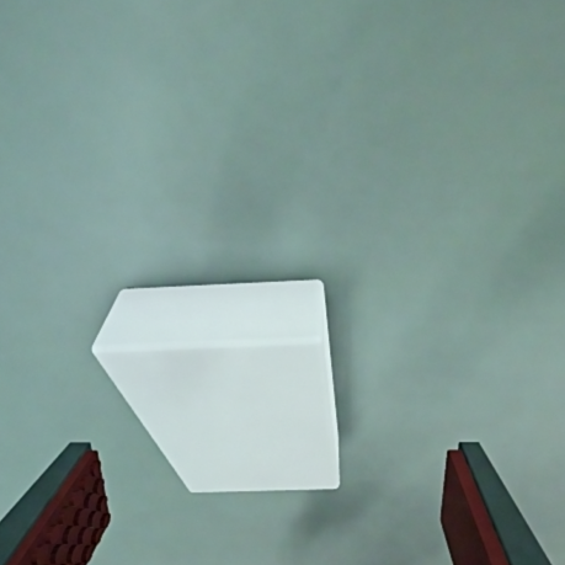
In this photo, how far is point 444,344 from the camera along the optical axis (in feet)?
0.505

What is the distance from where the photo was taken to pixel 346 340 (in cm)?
15.6

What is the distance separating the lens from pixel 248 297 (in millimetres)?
132

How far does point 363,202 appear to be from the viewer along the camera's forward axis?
11.2 centimetres

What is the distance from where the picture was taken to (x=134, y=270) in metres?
0.138

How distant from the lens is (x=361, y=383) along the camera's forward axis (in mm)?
176

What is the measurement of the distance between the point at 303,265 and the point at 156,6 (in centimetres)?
7.6

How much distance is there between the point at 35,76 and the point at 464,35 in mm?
94

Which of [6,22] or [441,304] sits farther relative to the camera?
[441,304]

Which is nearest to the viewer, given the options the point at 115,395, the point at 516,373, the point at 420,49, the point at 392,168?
the point at 420,49

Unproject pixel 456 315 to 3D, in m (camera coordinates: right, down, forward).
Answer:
(0.061, 0.011, 0.142)

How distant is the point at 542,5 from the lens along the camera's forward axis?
0.075m

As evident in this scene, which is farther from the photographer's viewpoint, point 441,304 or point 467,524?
point 441,304

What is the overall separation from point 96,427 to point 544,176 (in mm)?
213

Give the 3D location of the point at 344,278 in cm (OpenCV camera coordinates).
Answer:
(2.0, -0.2, 13.4)

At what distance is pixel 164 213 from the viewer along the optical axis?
12.0cm

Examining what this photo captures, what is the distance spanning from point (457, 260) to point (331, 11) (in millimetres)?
79
